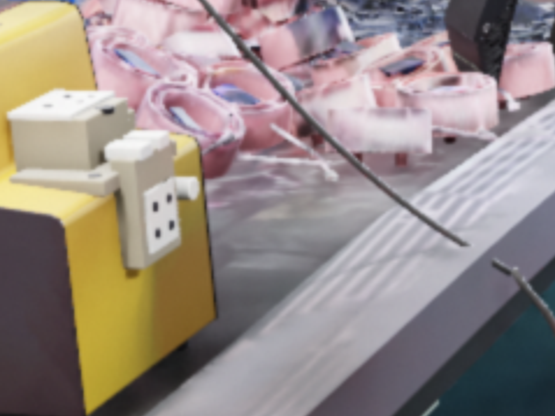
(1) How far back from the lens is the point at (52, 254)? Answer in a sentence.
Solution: Its depth is about 92 cm.
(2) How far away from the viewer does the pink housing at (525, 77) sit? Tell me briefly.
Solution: Roughly 138 cm from the viewpoint.
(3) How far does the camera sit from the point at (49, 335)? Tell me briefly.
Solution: 94 cm.
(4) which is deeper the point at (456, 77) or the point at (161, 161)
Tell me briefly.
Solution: Probably the point at (456, 77).
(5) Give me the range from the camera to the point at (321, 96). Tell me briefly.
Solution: Roughly 133 cm.
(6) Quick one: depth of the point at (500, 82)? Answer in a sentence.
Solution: It's 138 cm away.
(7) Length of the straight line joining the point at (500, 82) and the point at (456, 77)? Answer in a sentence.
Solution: It's about 4 cm.
